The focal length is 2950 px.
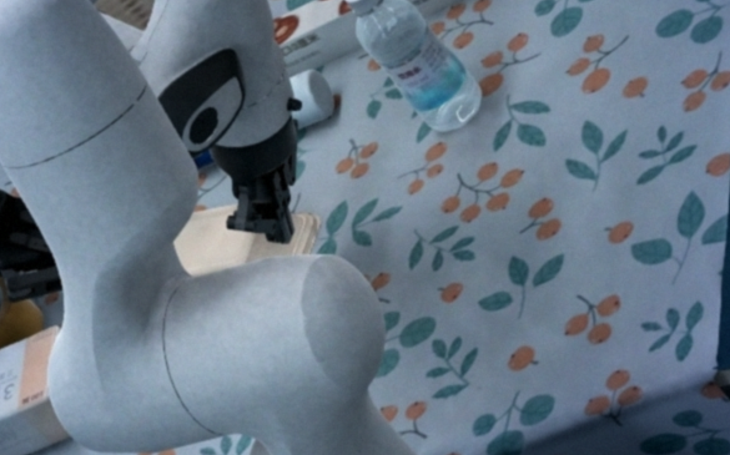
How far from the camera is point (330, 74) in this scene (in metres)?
2.800

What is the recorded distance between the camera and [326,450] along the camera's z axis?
6.557 feet

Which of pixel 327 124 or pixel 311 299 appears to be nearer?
pixel 311 299

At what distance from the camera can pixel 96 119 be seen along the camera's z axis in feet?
6.203

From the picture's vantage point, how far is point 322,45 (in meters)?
2.797

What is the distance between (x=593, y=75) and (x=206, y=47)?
0.412 meters

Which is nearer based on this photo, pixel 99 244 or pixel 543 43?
pixel 99 244

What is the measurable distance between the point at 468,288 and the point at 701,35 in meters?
0.297

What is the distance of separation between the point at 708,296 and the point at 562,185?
9.15 inches

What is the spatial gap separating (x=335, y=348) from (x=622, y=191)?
1.919ft

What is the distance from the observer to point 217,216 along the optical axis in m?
2.663

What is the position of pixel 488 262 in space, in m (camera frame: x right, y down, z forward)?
(0.104, 0.029, 2.487)

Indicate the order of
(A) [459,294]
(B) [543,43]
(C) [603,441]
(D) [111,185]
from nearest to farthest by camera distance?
(D) [111,185], (C) [603,441], (A) [459,294], (B) [543,43]

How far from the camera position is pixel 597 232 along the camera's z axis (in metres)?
2.433

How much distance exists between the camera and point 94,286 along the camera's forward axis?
1.941 m

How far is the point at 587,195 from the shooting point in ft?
8.106

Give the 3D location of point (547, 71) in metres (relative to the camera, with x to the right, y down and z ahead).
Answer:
(0.161, -0.138, 2.611)
